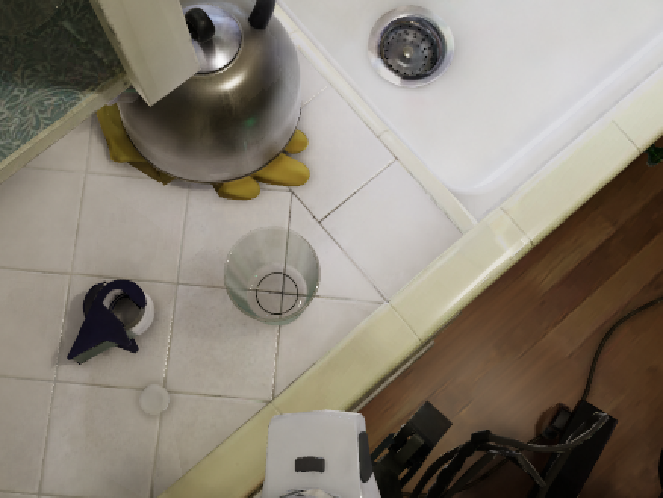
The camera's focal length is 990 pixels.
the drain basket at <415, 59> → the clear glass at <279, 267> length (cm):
42.5
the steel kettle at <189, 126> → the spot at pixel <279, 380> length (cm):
27.2
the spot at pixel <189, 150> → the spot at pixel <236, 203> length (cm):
10.9
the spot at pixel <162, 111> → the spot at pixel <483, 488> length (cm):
119.6
